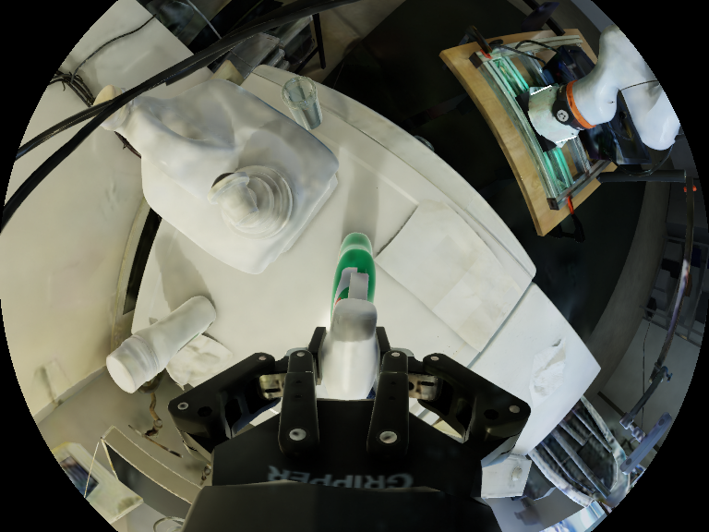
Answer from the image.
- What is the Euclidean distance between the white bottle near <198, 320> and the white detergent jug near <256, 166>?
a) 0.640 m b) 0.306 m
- b
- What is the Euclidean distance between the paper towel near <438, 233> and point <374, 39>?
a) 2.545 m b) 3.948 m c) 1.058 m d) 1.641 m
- d
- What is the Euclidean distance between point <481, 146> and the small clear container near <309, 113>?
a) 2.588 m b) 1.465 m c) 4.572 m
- b
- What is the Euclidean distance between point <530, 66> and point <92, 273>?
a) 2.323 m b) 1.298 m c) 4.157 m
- b
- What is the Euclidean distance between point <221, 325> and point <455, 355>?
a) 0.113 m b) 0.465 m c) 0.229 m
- b
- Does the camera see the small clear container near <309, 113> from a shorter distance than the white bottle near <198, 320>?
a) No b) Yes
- b
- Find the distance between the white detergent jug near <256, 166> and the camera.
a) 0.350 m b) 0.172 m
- b
